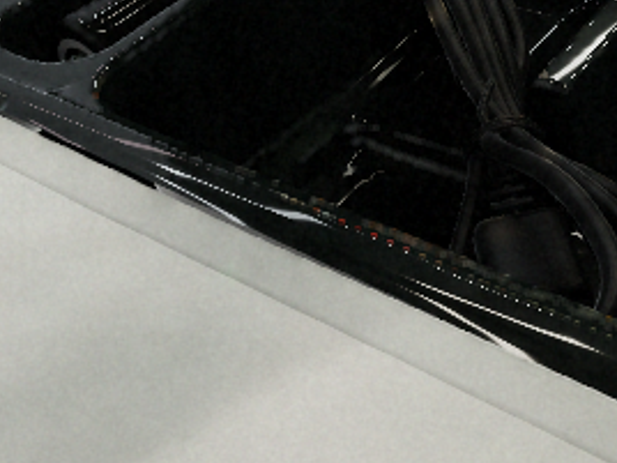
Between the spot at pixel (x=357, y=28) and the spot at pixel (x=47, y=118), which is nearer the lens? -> The spot at pixel (x=47, y=118)
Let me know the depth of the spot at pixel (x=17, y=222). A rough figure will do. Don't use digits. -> Ten centimetres
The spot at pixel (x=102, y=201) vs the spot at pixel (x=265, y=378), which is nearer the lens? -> The spot at pixel (x=265, y=378)
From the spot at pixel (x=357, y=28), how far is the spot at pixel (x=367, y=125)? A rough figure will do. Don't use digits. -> Two centimetres
